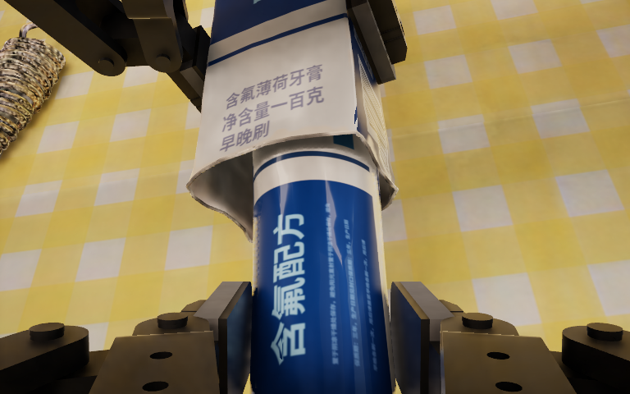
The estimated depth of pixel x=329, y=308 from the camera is 0.12 m.
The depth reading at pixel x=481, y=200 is 0.30 m.
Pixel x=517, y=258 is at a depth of 0.27 m.
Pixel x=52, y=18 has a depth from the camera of 0.17 m.
